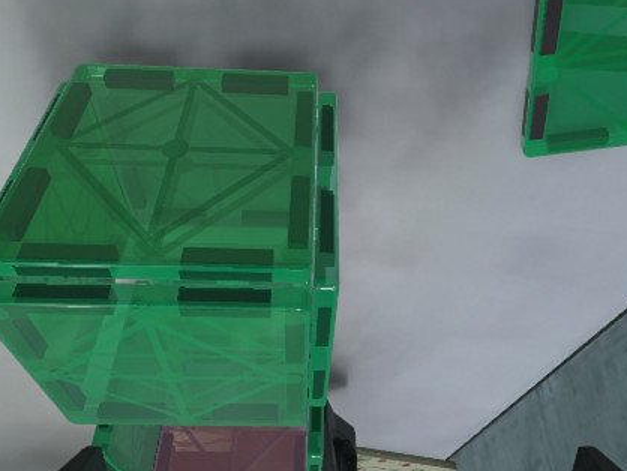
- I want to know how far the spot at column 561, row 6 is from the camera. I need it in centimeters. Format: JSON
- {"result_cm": 14.6}
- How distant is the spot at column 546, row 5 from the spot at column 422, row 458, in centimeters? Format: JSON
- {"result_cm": 42.9}
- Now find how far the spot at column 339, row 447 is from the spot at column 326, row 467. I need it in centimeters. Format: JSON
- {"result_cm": 4.8}
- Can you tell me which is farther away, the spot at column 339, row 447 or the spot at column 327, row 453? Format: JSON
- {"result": "spot at column 339, row 447"}
